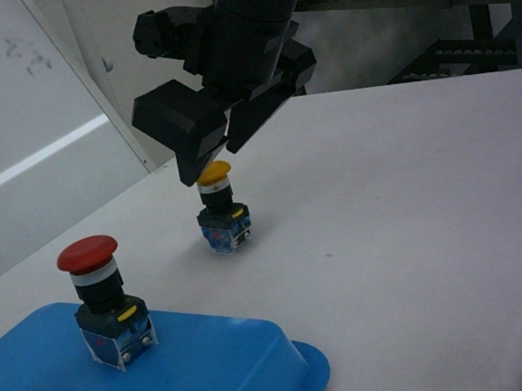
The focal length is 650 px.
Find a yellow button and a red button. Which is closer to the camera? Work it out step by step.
Yellow button: at (229, 231), depth ≈ 57.8 cm
Red button: at (100, 278), depth ≈ 39.0 cm
Compare the depths: 39.0 < 57.8
Answer: red button
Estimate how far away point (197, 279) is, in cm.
56.7
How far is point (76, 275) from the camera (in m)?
0.392
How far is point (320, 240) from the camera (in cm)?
56.4
